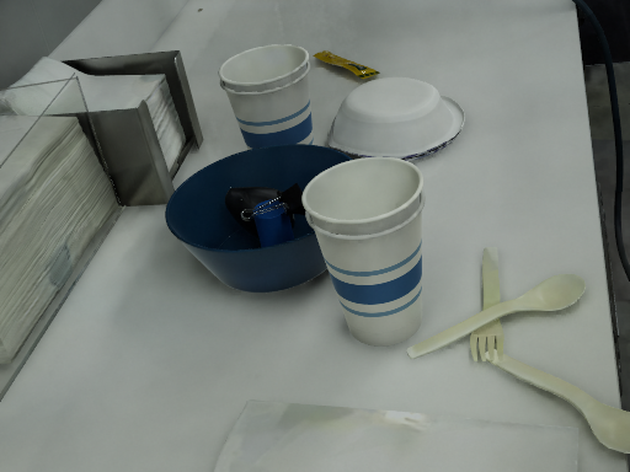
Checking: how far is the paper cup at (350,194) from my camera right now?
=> 0.724 m
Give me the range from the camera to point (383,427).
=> 0.651 m
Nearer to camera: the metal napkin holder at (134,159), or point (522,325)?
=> Point (522,325)
